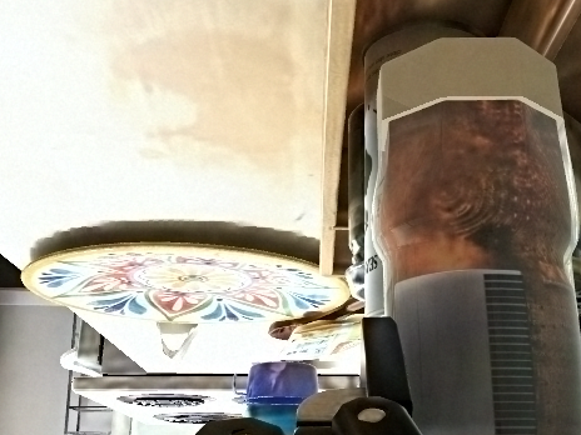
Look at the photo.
From where this photo was taken, how far away is the colourful patterned plate at pixel [256, 286]?

70.3cm.

How much further from the camera does the surface at [286, 389] appear to be than the surface at [463, 15]?

83.8cm.

The surface at [268, 375] is less than 80cm from camera, true? Return a boolean.

False

Estimate how far from the lens the surface at [153, 333] is.

83.4cm.

Please give distance of the surface at [366, 360] from the colourful patterned plate at pixel [256, 286].

56.2cm.

